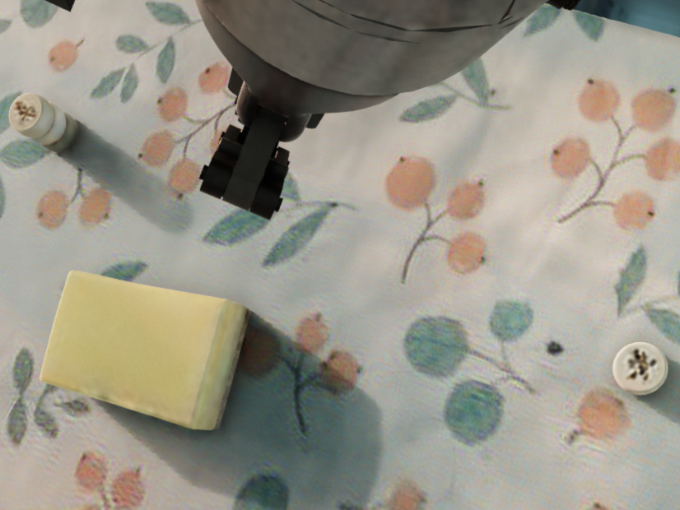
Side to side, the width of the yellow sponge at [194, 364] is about 65 millimeters.
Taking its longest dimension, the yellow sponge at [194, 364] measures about 103 millimeters.
